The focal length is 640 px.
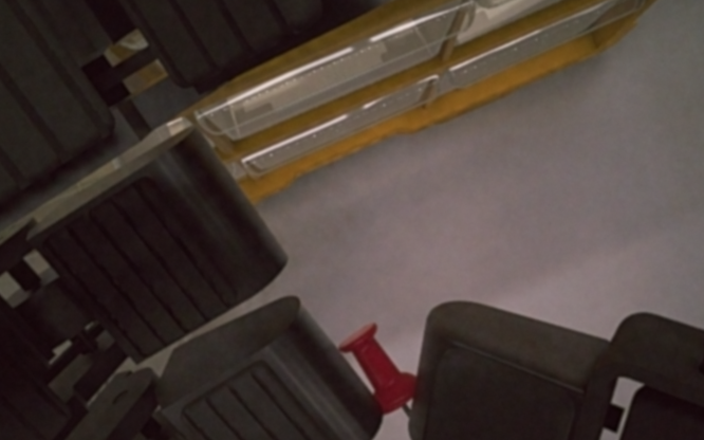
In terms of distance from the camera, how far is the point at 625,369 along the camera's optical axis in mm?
75

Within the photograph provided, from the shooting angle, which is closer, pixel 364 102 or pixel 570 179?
pixel 364 102

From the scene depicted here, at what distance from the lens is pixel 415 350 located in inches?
17.00

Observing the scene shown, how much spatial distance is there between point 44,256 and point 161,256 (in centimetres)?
1.5

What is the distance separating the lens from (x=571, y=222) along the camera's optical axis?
1.436ft

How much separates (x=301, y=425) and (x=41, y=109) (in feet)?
0.184

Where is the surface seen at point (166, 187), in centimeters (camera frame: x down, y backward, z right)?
(-0.4, -8.1, -2.4)

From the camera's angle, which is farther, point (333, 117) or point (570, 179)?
point (570, 179)

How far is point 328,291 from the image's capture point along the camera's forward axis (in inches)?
17.18

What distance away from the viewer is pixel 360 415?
0.307ft

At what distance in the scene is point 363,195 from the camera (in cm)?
44.2

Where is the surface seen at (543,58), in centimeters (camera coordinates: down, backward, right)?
(-10.6, -42.4, 12.6)

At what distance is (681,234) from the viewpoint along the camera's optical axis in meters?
0.436

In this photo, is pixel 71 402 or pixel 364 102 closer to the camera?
pixel 71 402

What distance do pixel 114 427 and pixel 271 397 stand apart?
0.078 ft

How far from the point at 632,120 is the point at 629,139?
0.013 m

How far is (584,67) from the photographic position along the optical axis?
447 millimetres
